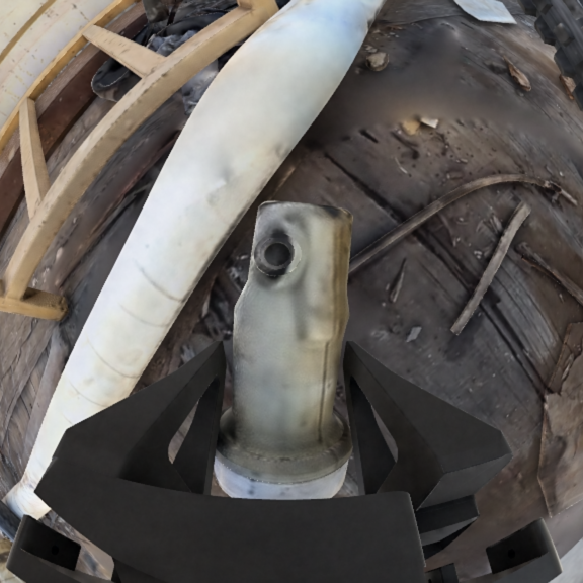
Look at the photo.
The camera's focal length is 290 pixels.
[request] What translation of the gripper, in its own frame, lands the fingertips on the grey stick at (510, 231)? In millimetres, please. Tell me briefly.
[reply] The move is 161 mm to the right, 39 mm up and 70 mm forward.
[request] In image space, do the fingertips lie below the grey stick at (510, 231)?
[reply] Yes.
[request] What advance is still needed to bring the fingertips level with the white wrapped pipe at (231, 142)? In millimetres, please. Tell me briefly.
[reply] Roughly 60 mm.
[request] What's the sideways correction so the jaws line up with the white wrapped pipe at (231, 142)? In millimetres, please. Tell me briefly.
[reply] Something like 27 mm to the left.
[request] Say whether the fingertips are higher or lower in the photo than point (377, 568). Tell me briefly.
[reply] The fingertips are higher in the photo.
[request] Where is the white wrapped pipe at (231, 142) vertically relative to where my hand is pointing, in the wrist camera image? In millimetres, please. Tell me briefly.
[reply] Target offset 82 mm up.
